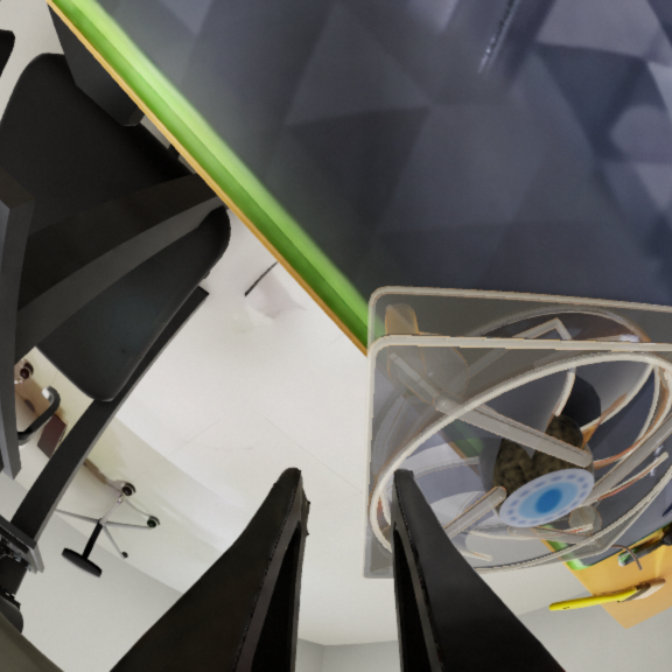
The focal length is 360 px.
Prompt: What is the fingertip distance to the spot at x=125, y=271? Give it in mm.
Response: 261

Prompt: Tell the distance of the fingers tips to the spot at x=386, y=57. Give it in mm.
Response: 107

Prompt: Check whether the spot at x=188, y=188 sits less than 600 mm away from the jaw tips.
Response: yep

